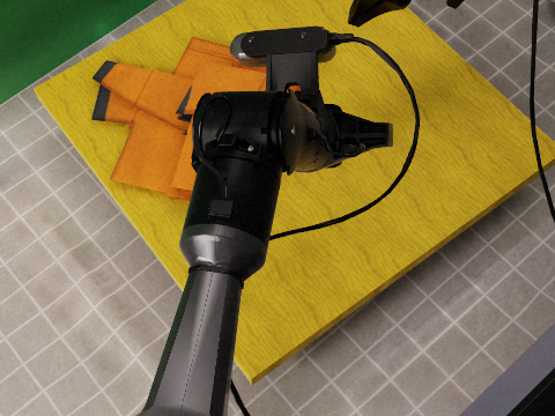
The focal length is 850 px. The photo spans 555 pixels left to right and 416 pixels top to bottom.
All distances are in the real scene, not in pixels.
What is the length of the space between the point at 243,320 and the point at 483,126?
0.34 meters

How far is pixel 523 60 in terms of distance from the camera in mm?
1081

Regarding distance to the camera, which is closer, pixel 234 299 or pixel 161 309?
pixel 234 299

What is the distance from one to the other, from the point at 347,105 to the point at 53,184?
364 mm

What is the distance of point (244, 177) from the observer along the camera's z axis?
544 mm

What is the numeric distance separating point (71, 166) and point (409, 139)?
409 millimetres

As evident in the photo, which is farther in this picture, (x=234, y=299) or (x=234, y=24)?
(x=234, y=24)

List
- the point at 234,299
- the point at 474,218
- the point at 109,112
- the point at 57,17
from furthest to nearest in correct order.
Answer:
the point at 57,17
the point at 109,112
the point at 474,218
the point at 234,299

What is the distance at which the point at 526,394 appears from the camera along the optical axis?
34.2 centimetres

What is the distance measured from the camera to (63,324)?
93.6 cm

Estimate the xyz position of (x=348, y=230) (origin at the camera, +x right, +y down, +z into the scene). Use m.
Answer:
(0.074, 0.023, 0.884)

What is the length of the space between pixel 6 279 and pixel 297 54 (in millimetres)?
475

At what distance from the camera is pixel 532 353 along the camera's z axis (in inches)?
14.21

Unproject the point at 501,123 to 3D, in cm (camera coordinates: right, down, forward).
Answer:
(24.6, -9.4, 93.9)

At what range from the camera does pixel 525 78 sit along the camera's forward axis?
1.07 metres

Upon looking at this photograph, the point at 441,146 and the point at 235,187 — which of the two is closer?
the point at 235,187

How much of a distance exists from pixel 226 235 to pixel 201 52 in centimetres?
51.4

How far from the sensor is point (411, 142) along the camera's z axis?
93.2cm

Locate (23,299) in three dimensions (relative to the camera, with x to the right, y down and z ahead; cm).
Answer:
(-28.4, 10.3, 95.2)

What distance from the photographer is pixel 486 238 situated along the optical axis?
3.168 ft

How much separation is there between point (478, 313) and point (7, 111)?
0.63 metres

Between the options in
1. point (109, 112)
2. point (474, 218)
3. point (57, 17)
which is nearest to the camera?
point (474, 218)

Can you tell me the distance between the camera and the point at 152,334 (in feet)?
3.04
